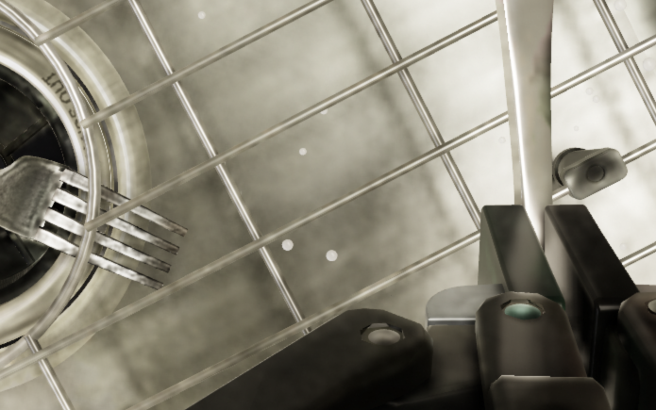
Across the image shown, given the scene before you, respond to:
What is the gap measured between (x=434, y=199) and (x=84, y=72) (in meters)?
0.12

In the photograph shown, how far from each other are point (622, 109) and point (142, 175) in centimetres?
15.5

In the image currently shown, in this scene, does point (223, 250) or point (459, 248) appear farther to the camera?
point (223, 250)

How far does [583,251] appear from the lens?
148 mm

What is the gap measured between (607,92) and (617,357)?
19.4cm

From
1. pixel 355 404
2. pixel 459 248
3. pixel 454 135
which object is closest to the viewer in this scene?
pixel 355 404

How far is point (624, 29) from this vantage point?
0.995 feet

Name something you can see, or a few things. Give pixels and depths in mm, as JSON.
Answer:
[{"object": "fork", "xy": [30, 190], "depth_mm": 316}]

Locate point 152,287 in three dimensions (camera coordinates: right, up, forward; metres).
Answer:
(-0.057, -0.027, 0.320)

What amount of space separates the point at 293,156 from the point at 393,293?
5.5 cm

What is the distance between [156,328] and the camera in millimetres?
325

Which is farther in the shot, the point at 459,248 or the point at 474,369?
the point at 459,248

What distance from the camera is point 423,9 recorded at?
1.011 ft

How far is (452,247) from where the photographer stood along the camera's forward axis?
0.28 metres

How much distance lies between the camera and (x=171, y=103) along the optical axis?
31.7 centimetres

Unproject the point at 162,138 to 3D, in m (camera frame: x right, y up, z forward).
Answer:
(-0.053, 0.022, 0.318)

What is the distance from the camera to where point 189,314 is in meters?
0.32

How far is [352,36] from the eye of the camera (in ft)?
1.02
